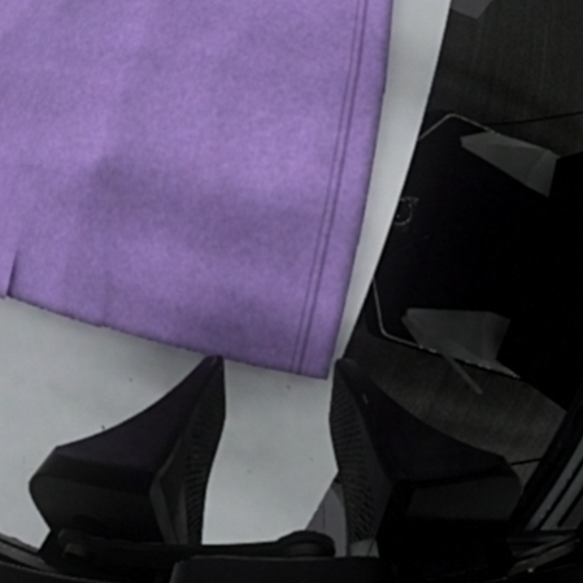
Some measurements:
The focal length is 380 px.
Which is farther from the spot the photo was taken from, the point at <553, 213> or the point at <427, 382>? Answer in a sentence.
The point at <427, 382> is more distant.
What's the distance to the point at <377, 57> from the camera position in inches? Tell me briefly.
About 6.2 inches from the camera.
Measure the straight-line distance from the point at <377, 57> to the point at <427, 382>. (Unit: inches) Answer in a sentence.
I get 36.0 inches.
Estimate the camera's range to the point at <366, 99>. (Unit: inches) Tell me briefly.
Maybe 6.4 inches.
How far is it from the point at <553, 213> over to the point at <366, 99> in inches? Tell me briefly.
About 23.3 inches.
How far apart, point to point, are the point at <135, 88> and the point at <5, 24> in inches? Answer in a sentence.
The distance is about 5.5 inches.
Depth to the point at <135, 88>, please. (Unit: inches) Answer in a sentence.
I'd say 6.5 inches.
